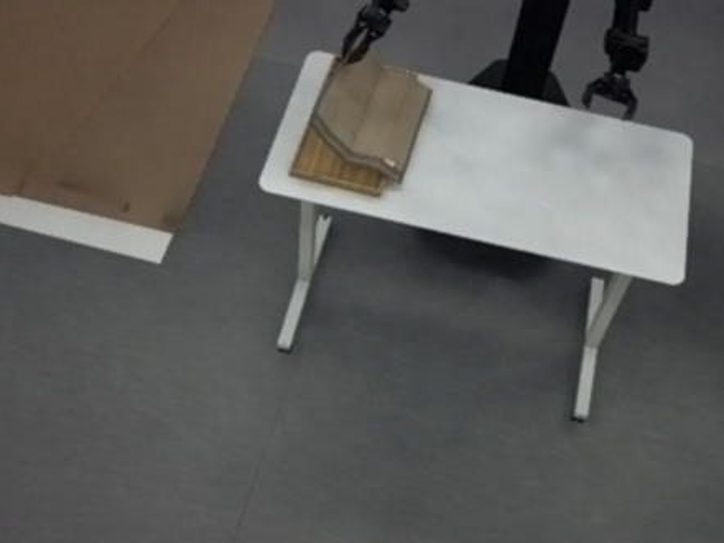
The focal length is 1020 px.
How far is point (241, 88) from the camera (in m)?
4.072
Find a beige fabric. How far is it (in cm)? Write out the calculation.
Pixel: (387, 107)
Edges: (327, 79), (414, 146)
Span in the image = √((414 − 327)² + (146 − 79)²) = 110 px
Physical span ≈ 31.0 cm
Distance from the camera = focal length × physical span ÷ span in the image = 1020 × 31.0 ÷ 110 = 287.5 cm
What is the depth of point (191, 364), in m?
3.380
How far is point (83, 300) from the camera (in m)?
3.462
